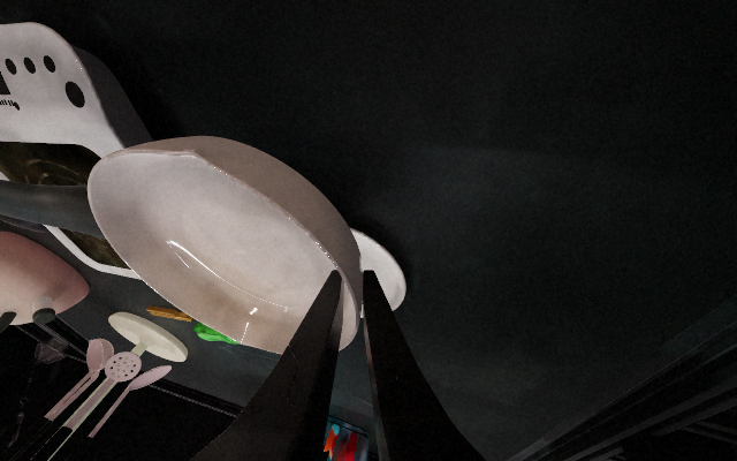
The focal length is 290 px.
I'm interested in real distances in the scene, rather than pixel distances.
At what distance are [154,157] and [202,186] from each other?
0.061 feet

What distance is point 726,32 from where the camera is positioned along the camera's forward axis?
0.293 ft

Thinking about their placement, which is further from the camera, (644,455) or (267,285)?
(644,455)

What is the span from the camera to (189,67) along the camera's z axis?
147mm

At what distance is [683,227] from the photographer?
0.427ft

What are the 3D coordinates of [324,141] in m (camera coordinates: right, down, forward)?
(-0.023, -0.047, 0.153)

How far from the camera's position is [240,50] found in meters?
0.134

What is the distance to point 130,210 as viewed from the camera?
11.9 centimetres

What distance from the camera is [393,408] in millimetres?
69

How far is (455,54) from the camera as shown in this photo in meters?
0.112

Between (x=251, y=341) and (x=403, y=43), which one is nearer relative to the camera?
(x=403, y=43)

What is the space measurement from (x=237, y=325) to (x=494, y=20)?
0.177 m

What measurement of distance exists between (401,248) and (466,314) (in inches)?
2.94

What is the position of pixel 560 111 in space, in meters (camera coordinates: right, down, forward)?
(0.076, -0.047, 0.115)

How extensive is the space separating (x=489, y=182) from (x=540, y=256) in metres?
0.056

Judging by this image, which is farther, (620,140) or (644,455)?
(644,455)

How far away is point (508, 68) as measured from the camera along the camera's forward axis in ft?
0.362
